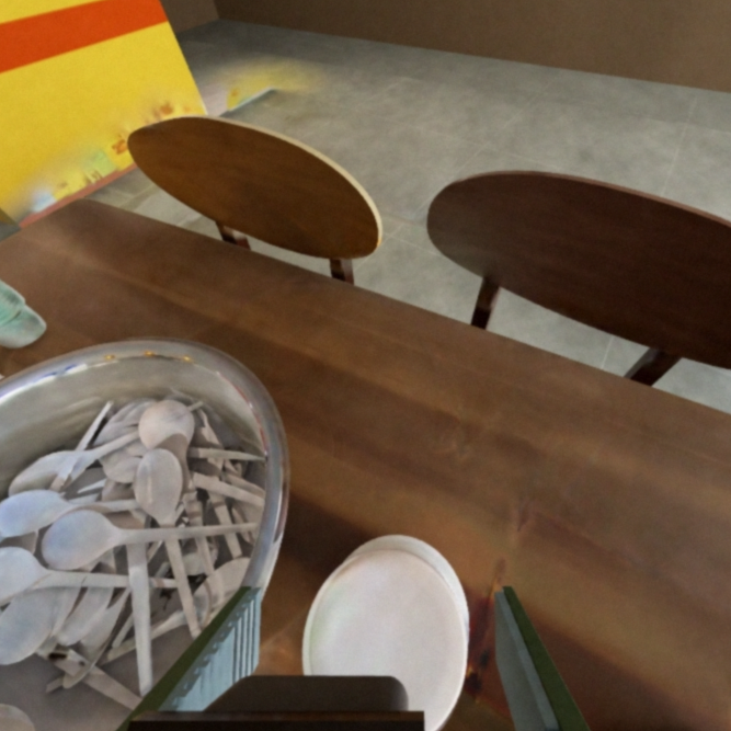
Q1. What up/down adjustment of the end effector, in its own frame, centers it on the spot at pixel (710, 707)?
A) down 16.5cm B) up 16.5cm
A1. A) down 16.5cm

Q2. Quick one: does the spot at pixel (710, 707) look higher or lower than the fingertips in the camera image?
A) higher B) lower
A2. B) lower

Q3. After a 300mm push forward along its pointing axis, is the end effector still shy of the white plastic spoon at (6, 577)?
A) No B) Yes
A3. A) No

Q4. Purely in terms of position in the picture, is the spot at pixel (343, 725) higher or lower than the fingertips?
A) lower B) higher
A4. A) lower

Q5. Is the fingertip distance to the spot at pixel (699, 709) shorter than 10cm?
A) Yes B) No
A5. B) No

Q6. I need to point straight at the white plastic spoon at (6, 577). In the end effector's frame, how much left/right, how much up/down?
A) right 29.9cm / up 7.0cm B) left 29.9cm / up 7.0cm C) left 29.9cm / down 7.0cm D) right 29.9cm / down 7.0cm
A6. C) left 29.9cm / down 7.0cm

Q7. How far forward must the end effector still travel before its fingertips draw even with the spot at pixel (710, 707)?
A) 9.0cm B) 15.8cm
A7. B) 15.8cm

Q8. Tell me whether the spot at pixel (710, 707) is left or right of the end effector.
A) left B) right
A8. B) right

